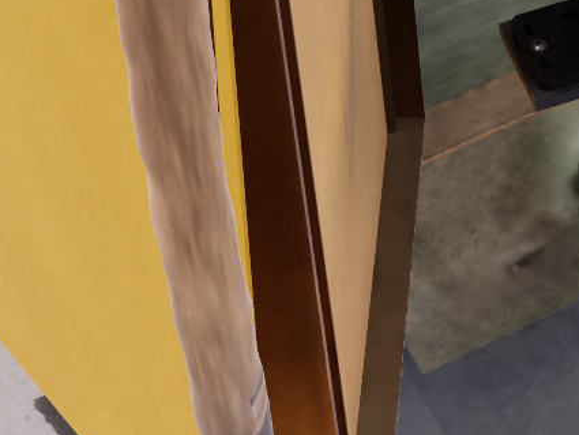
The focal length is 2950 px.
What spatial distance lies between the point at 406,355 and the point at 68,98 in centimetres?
69.1

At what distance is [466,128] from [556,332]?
0.644ft

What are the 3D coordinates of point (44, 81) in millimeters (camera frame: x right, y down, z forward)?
(-156, -87, 1885)

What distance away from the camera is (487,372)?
96.82 inches

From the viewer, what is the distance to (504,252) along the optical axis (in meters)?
2.508

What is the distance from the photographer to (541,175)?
2.486 metres

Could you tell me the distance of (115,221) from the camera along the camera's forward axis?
1895 millimetres

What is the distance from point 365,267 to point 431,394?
25.9 centimetres

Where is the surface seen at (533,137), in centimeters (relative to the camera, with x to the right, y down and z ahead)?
(20.3, -6.7, 244.7)

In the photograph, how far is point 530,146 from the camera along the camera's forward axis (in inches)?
96.64

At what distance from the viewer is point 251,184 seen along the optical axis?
1.679 meters

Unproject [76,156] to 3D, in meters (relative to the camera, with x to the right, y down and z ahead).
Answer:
(-0.136, -0.039, 1.900)

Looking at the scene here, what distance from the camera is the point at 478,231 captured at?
8.173 feet

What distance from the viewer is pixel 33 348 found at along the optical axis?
2.200m

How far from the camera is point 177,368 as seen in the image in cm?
192.6

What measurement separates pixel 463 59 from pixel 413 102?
13.3 cm

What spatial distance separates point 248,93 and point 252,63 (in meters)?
0.025
